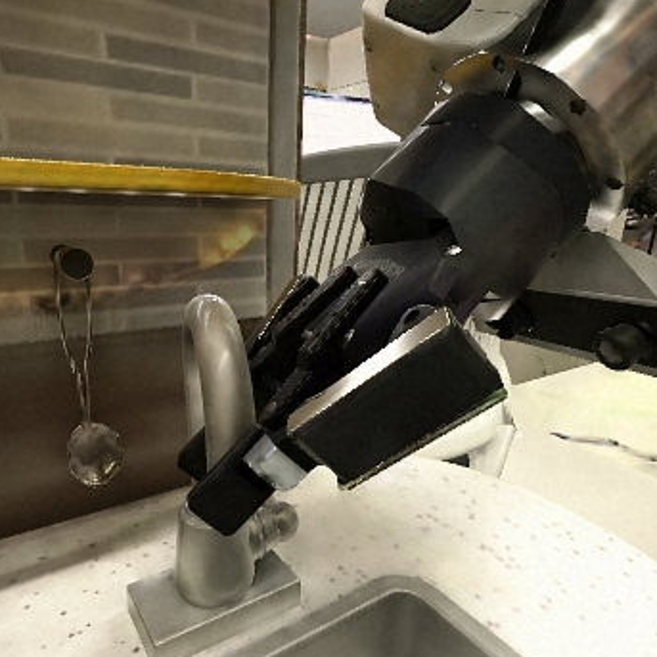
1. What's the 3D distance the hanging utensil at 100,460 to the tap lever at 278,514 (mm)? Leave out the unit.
120
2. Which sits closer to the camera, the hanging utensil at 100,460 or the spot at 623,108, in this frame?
spot at 623,108
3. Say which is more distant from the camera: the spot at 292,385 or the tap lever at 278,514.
tap lever at 278,514
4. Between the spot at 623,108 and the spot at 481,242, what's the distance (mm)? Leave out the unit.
61
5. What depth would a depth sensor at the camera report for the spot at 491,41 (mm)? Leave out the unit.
186
